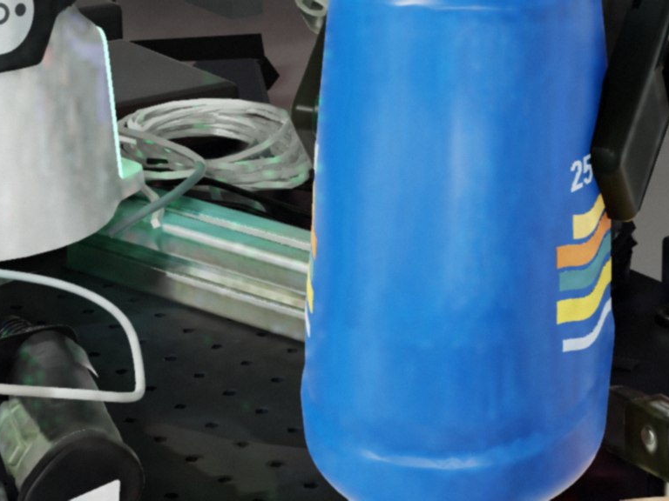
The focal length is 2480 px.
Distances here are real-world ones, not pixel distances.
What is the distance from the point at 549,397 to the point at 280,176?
95.7 centimetres

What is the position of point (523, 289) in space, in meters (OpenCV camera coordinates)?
(0.030, 0.006, 0.390)

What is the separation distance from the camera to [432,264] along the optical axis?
38.5 cm

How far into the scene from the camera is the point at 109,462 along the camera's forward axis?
3.071 ft

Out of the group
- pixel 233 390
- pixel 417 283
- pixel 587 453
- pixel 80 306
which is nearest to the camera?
pixel 417 283

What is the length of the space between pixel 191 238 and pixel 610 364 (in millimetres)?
768

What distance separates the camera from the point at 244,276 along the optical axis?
3.825 ft

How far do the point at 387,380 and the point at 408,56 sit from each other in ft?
0.169

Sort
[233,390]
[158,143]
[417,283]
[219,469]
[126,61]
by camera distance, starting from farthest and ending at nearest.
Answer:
[126,61], [158,143], [233,390], [219,469], [417,283]

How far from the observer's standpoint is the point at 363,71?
0.388m

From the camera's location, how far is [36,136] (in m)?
1.127

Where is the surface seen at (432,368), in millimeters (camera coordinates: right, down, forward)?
(15, 19, 389)

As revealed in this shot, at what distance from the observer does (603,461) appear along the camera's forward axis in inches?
41.17

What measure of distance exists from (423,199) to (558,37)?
33 mm

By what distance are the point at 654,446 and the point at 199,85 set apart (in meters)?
0.578

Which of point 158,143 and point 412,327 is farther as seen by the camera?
point 158,143

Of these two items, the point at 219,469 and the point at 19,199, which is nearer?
the point at 219,469

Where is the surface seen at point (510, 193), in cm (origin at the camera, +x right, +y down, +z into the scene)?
(2.7, -0.9, 38.5)

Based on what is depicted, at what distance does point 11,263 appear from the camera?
3.767 ft

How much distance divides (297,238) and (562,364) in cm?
77.3

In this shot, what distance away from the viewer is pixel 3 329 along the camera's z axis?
44.17 inches

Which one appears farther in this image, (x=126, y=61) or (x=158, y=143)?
(x=126, y=61)

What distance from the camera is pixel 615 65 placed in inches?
15.94
